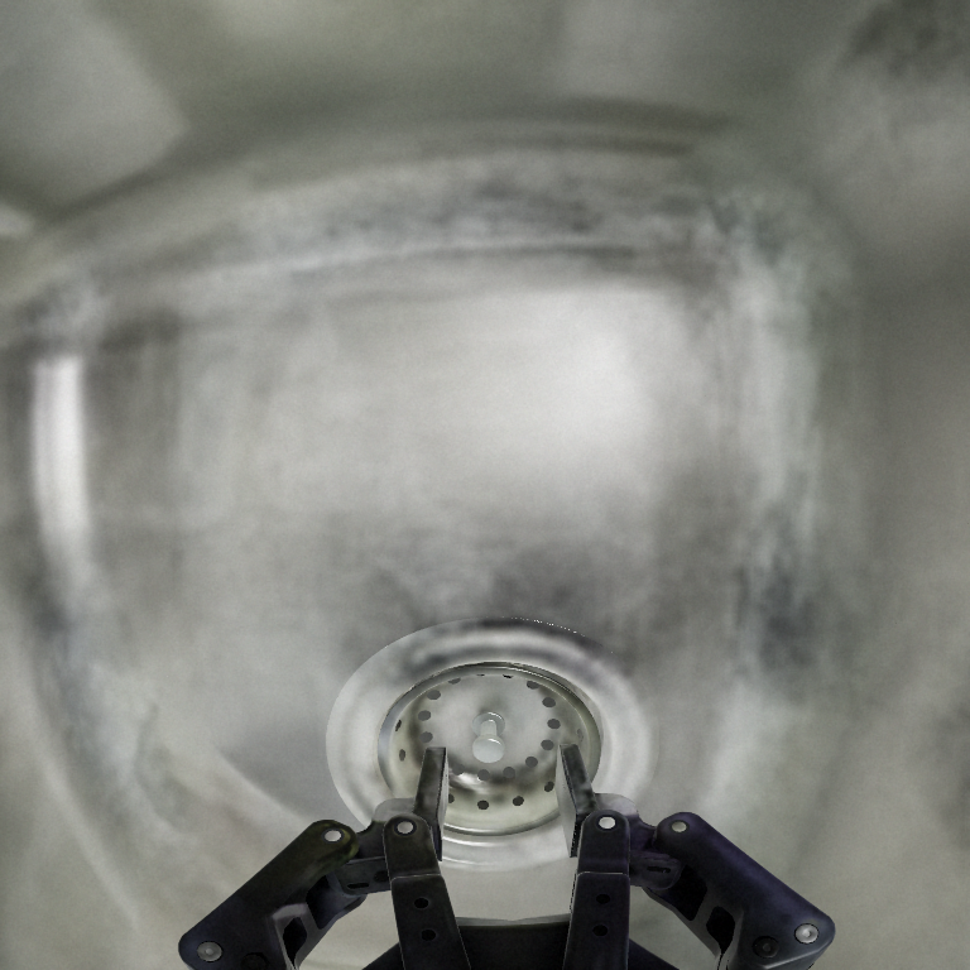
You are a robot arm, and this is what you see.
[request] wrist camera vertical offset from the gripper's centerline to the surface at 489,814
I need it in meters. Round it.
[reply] down: 0.04 m
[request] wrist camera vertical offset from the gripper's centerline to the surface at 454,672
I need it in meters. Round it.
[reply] up: 0.03 m
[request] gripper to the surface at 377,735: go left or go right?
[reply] left
